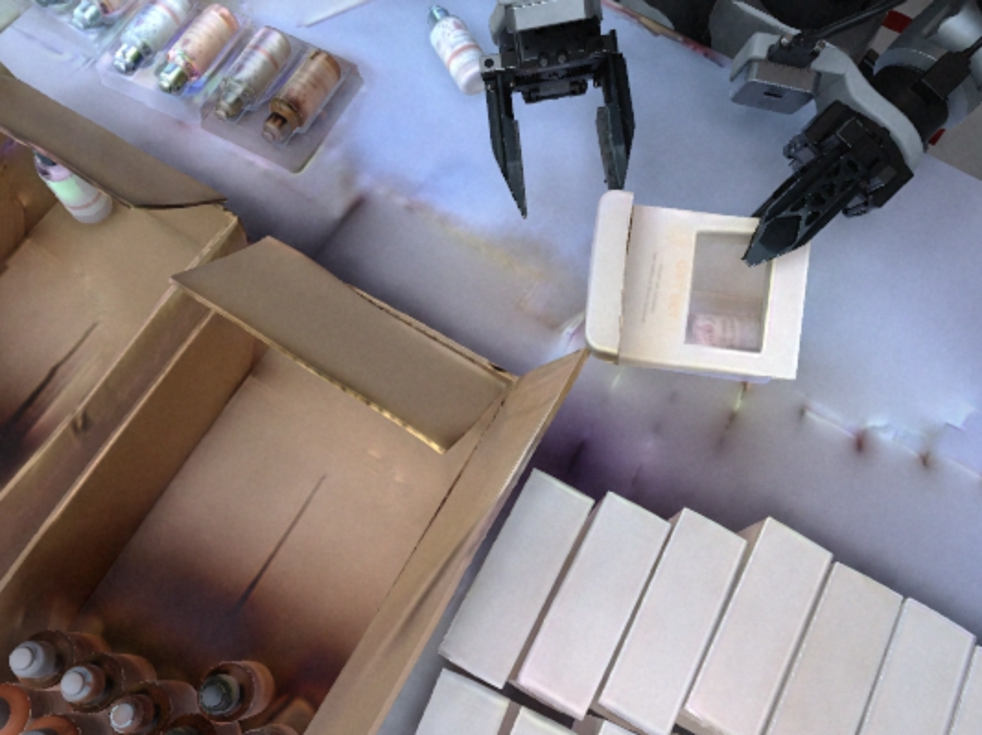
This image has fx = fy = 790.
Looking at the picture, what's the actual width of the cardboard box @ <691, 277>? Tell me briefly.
Looks like 9.1 cm.
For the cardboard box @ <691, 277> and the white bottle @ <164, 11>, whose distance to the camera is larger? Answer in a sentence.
It would be the white bottle.
